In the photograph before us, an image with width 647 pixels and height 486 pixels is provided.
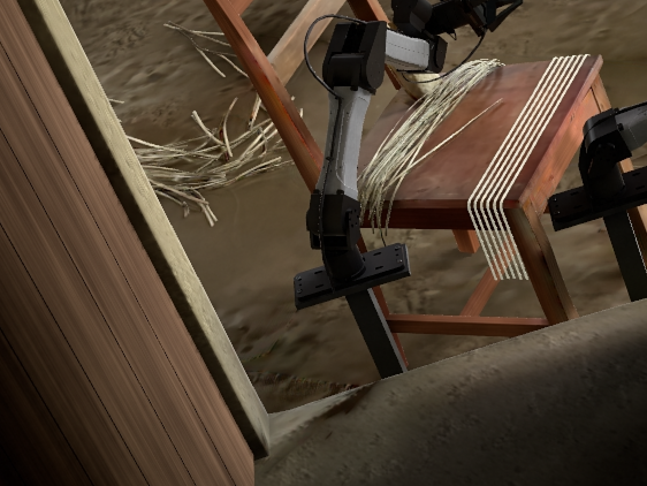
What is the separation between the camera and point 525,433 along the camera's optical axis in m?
3.155

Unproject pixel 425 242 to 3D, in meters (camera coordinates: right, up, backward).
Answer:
(0.221, 0.001, -4.221)

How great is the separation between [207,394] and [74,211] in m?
0.536

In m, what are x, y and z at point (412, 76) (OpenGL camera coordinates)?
(0.173, 0.322, -3.769)

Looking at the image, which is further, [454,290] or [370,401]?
[454,290]

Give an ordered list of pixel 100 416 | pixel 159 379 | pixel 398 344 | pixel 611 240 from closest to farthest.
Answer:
pixel 100 416, pixel 159 379, pixel 611 240, pixel 398 344

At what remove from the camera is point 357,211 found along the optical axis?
3.358 m

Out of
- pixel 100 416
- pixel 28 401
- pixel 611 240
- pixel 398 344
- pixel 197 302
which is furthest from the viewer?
pixel 398 344

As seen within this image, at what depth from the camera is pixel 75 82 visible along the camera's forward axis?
9.375 ft

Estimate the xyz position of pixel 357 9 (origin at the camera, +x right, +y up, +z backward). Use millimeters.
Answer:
(66, 456, -3809)

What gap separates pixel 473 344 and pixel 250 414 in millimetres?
770

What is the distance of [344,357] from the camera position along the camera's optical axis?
402.4cm

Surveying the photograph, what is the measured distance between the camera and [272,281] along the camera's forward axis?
429.4cm

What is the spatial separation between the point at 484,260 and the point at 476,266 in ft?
0.072

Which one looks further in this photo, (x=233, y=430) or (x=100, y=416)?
(x=233, y=430)

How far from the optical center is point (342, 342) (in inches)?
159.97

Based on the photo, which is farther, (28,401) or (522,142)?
(522,142)

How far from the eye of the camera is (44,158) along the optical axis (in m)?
2.666

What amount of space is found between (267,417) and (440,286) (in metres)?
0.796

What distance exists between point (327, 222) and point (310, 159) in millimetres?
297

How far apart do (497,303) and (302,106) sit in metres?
0.995

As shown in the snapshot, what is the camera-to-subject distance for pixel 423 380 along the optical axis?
3.348 m

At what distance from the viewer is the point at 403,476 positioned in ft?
10.426
